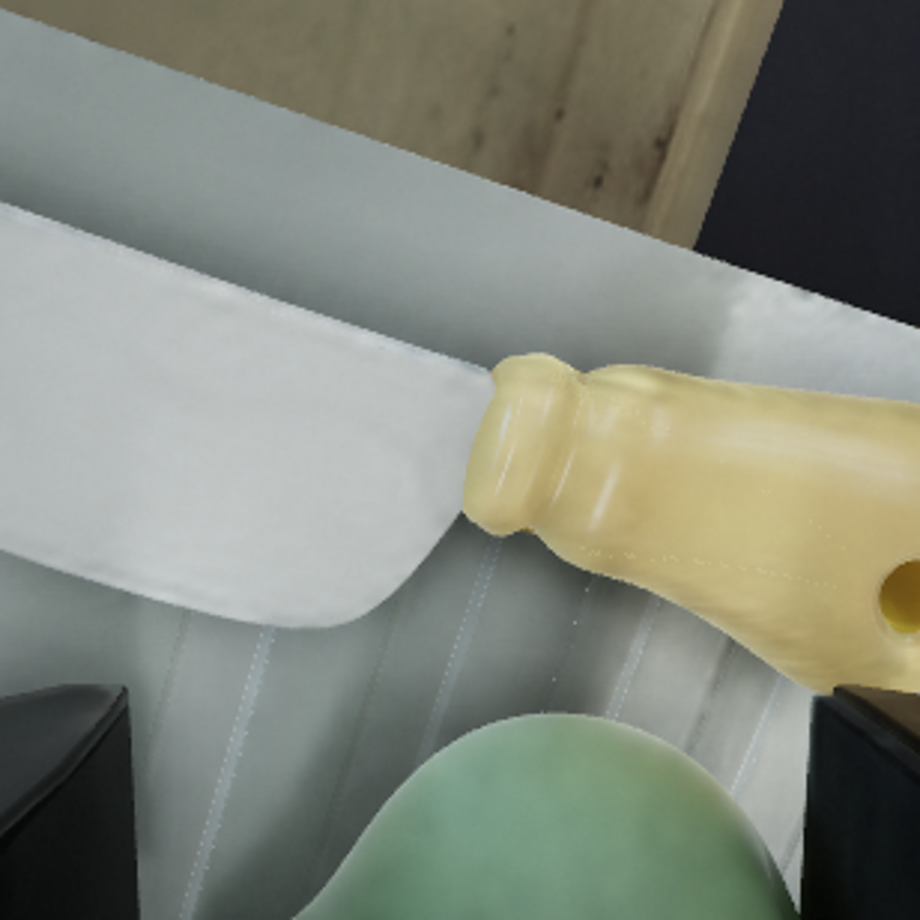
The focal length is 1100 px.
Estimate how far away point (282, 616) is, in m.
0.087
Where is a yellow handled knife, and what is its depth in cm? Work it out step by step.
Pixel: (330, 458)
Edge pixels: (285, 627), (360, 328)
Apparent size = √((360 - 285)² + (627 - 328)²) = 308 px
Real size ≈ 2.5 cm
Distance = focal length · real size / apparent size = 1100 · 2.5 / 308 = 8.9 cm
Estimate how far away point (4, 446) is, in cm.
7.7
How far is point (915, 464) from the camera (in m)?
0.089
